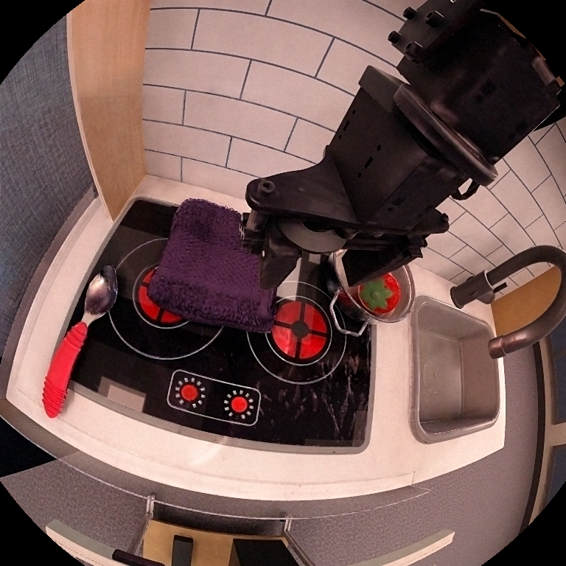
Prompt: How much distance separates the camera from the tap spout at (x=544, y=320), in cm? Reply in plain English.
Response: In this image, the depth of the tap spout at (x=544, y=320) is roughly 11.7 cm.

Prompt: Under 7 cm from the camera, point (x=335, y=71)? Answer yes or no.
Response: no

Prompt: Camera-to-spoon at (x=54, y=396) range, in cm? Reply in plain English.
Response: Along the camera's viewing axis, the spoon at (x=54, y=396) is 10.1 cm out.

